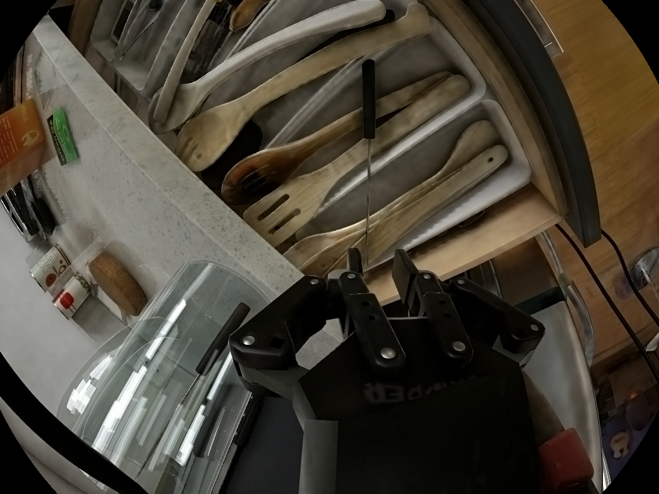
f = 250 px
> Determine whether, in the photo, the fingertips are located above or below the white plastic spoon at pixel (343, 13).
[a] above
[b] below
[b]
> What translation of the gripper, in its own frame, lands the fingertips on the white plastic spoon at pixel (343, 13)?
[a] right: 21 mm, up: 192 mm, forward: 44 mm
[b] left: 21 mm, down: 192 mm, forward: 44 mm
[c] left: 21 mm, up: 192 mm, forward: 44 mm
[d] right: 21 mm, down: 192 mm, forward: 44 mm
[c]
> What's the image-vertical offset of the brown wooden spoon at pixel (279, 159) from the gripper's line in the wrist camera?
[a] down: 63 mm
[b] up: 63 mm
[b]
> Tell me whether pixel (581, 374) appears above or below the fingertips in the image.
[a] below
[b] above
[a]
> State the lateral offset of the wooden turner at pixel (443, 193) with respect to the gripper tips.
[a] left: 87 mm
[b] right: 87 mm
[b]
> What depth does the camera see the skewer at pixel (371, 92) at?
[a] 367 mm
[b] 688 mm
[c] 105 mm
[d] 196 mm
[d]
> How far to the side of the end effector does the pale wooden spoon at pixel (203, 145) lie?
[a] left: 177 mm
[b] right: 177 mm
[a]
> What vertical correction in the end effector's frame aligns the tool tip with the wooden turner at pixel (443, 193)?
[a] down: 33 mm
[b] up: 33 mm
[b]
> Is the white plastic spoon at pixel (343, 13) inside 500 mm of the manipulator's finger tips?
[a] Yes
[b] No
[a]
